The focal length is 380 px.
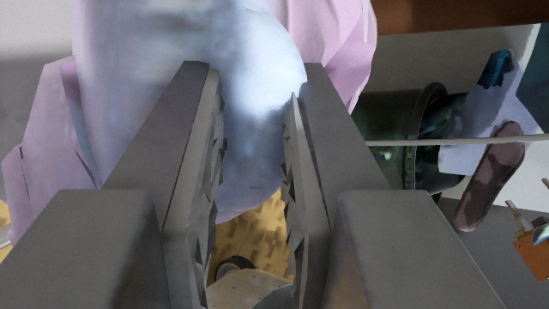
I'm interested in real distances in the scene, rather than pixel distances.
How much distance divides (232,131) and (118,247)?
0.128 ft

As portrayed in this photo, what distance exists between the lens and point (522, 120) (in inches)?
40.94

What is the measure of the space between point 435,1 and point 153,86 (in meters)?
0.661

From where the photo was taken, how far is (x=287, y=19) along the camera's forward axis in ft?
0.291

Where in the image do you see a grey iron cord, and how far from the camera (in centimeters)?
(430, 142), 36.6 centimeters

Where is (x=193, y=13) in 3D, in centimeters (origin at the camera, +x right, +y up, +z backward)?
(-1.3, 2.3, -6.3)

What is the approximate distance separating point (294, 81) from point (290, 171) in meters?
0.017

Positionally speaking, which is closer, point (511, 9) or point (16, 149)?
point (16, 149)

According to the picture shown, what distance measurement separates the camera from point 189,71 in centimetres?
6.1

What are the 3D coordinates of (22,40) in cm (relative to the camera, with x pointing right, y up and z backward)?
(-10.4, 4.7, -15.7)

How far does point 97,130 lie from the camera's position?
0.082m

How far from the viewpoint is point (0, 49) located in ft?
0.496

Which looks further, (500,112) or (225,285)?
(500,112)

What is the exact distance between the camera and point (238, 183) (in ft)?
0.211

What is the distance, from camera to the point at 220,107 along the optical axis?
5.9 centimetres

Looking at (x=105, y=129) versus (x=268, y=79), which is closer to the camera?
(x=268, y=79)

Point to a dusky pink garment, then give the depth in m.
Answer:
(472, 203), 1.007 m

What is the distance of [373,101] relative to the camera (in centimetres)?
108.0
